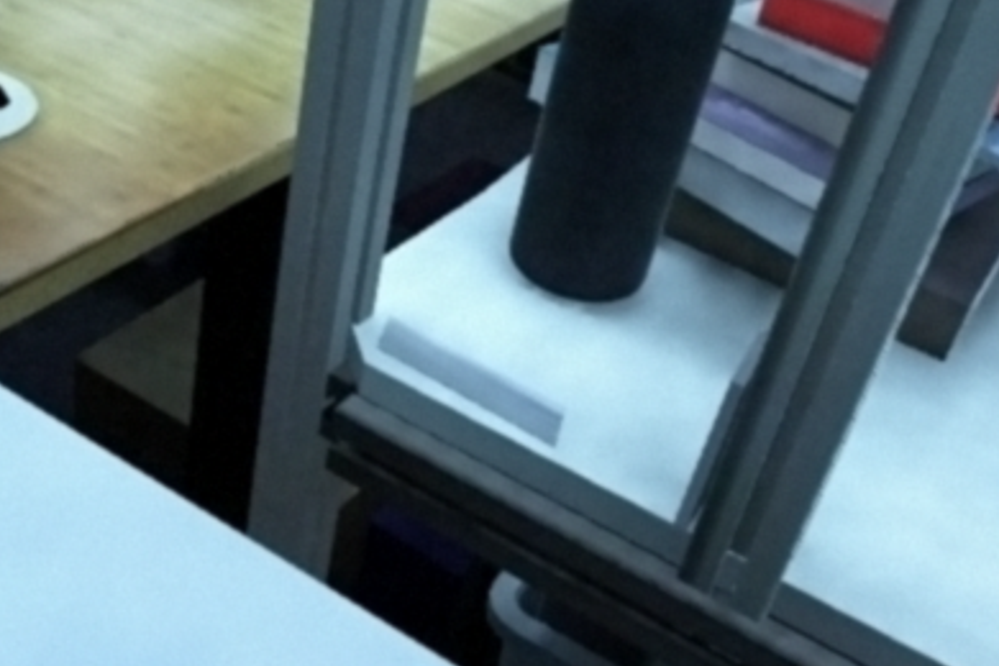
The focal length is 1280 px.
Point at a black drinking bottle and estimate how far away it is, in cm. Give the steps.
Position in the image: (585, 190)
Edge pixels: (556, 52), (704, 98)
Size in the image = sqrt((704 - 556)^2 + (98 - 52)^2) = 155 px
Real size ≈ 7.7 cm
Distance = focal length * real size / size in the image = 1280 * 7.7 / 155 = 63.6 cm
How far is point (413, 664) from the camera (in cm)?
30.2
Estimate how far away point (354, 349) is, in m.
0.63
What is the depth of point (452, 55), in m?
0.82
